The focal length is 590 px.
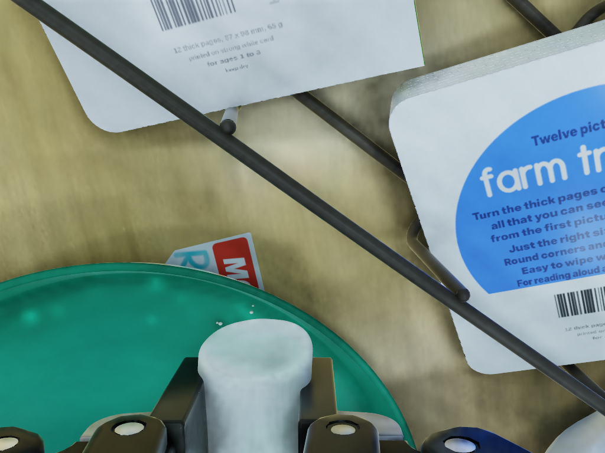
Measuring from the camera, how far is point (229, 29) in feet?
0.46

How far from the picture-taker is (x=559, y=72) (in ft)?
0.44

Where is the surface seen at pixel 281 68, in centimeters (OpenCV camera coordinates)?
(-0.5, -3.9, 14.3)

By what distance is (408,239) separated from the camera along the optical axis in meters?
0.18

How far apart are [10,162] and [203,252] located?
6.1 centimetres

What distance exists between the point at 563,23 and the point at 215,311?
0.14 meters

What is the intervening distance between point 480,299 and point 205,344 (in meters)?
0.09

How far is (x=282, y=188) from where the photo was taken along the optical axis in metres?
0.12

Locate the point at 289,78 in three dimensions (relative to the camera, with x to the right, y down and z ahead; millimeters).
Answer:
(-3, -36, 144)

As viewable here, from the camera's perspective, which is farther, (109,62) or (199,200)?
(199,200)

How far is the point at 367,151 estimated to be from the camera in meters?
0.17

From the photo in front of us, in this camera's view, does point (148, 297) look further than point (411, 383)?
No

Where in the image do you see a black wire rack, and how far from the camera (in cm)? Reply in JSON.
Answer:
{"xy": [42, 12], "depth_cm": 11.0}

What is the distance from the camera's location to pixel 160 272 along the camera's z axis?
0.16 meters

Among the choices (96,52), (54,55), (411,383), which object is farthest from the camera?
(411,383)

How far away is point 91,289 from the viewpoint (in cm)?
17.5

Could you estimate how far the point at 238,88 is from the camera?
0.15 metres

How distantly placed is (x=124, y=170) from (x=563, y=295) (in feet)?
0.44
